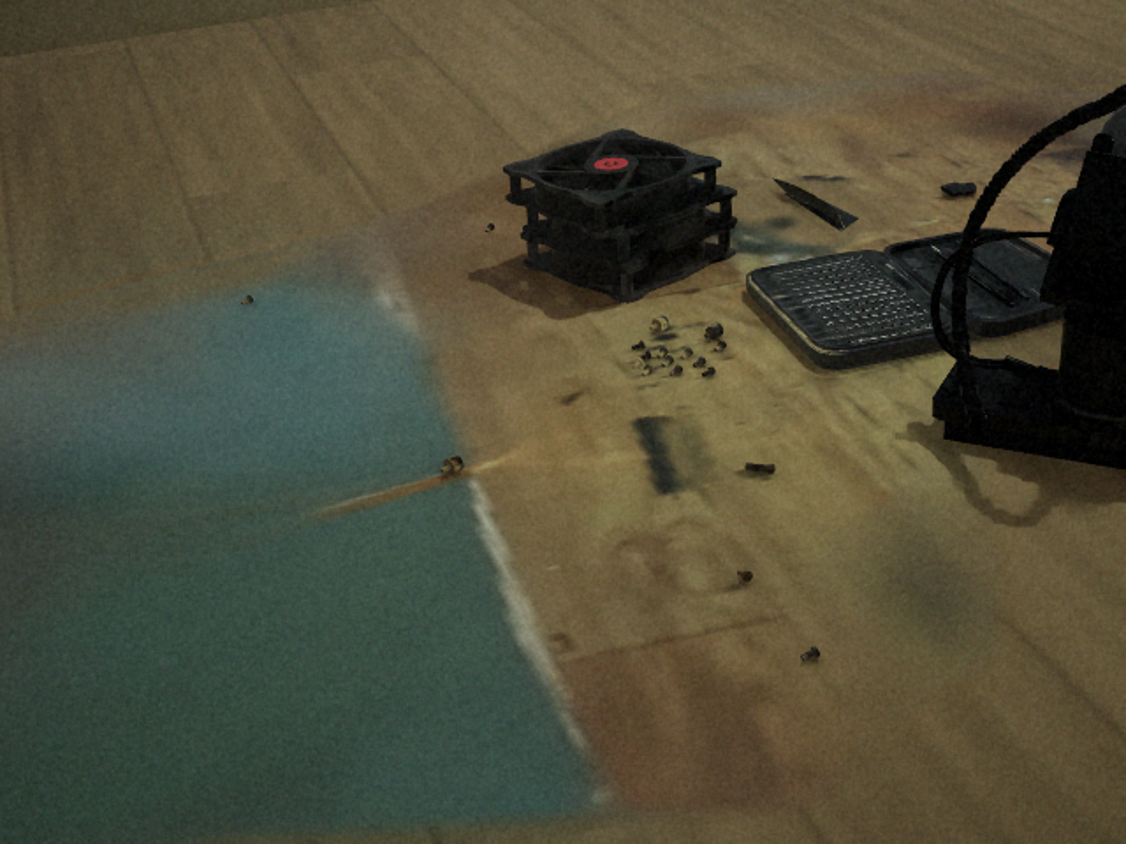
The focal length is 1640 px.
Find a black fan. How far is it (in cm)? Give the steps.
Pixel: (636, 192)
Endpoints: (530, 209), (702, 154)
Size in the image = sqrt((702 - 530)**2 + (209 - 154)**2) = 181 px
Actual size ~ 13.6 cm
Depth = focal length * actual size / size in the image = 1640 * 13.6 / 181 = 123.2 cm
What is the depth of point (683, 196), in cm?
122.0
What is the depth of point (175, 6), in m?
2.16
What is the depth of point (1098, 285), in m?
0.95
